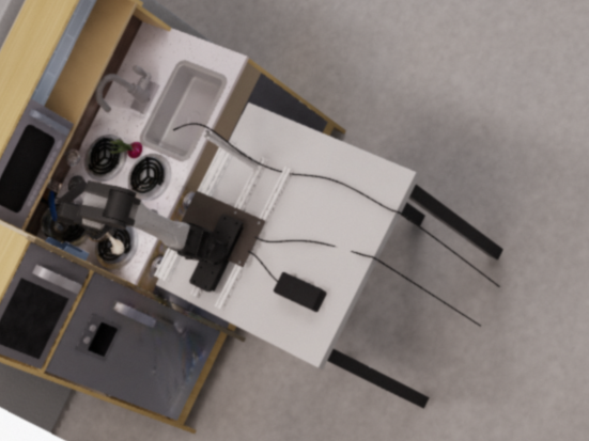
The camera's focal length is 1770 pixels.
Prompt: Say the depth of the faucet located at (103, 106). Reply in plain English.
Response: The picture puts the faucet located at (103, 106) at a depth of 15.7 ft.

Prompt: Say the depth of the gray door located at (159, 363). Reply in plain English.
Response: The picture puts the gray door located at (159, 363) at a depth of 16.3 ft.

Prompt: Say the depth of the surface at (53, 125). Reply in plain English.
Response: The picture puts the surface at (53, 125) at a depth of 15.0 ft.

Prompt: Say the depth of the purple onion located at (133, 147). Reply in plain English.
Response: The picture puts the purple onion located at (133, 147) at a depth of 15.9 ft.

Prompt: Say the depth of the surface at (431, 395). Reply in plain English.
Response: The picture puts the surface at (431, 395) at a depth of 16.1 ft.

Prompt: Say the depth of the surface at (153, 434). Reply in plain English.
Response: The picture puts the surface at (153, 434) at a depth of 17.4 ft.

